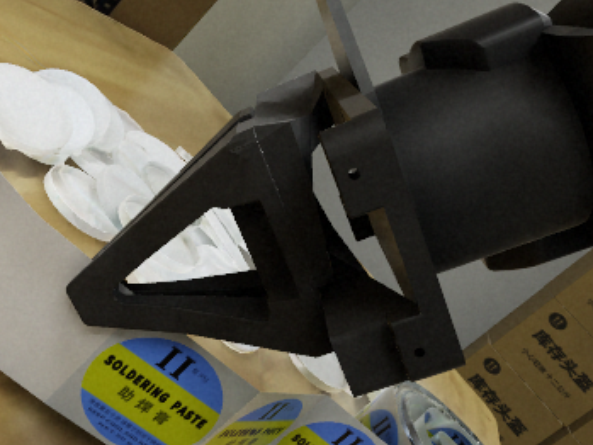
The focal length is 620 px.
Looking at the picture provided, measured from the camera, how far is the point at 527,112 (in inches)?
5.98

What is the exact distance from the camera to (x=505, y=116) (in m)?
0.15

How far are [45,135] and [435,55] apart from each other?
0.22m

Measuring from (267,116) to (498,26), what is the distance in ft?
0.20

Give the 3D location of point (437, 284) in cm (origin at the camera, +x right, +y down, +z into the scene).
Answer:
(3.0, 1.4, 13.7)

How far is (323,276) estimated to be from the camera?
0.17m

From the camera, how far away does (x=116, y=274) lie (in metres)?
0.18

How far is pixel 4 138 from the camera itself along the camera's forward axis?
0.29 metres

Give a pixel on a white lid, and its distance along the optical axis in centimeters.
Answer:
(19, 92), 31.4 centimeters

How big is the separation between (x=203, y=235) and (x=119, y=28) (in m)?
0.45

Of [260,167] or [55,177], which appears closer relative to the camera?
[260,167]

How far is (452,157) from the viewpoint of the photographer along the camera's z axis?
6.02 inches

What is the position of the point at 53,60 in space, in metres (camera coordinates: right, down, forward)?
(-0.195, -0.130, 0.484)

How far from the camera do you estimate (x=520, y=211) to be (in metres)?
0.16

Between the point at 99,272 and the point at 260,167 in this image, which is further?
the point at 99,272

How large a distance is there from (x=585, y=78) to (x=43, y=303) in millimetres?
161

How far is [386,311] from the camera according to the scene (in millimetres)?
147
